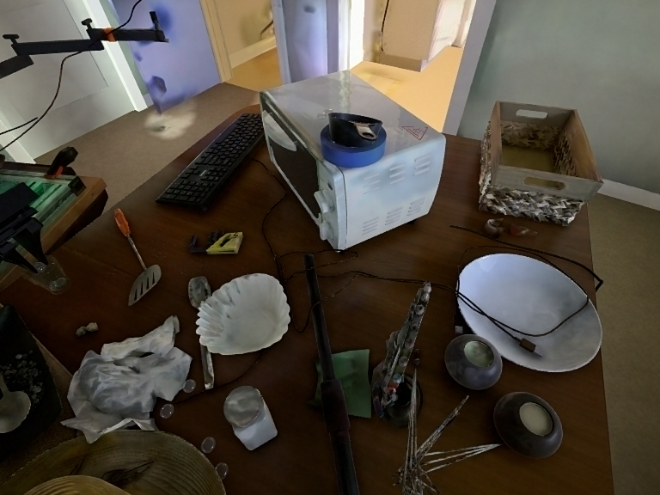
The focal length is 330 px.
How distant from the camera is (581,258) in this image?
25.31 inches

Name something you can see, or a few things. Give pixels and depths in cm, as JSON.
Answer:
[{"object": "black keyboard", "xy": [220, 171], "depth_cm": 81.9}, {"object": "white toaster oven", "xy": [374, 195], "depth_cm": 56.2}, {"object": "crate", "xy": [565, 171], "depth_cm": 75.0}, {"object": "dark candle holder", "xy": [517, 430], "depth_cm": 40.2}, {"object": "long black pole", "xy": [338, 411], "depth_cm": 42.5}, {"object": "white crumpled plastic bag", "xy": [120, 397], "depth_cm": 46.4}]

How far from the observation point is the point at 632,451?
107.7 centimetres

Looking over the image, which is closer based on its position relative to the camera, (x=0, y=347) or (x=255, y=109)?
(x=0, y=347)

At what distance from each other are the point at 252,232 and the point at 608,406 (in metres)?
1.388

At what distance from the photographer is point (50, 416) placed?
0.440 metres

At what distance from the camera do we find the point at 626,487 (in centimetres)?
101.5

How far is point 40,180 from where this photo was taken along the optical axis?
33.28 inches

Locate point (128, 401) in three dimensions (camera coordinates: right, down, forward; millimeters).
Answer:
(-287, 220, 465)

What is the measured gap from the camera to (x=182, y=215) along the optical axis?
0.749m

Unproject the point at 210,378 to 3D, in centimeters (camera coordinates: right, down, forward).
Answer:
(-18.3, 20.1, 50.1)

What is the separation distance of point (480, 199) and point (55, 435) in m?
0.865

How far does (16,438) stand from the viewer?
0.428m

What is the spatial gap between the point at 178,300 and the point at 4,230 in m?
0.261

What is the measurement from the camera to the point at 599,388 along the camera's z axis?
0.483m

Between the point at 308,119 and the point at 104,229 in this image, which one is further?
the point at 104,229

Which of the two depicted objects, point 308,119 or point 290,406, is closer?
point 290,406

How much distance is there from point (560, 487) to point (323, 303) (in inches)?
15.81
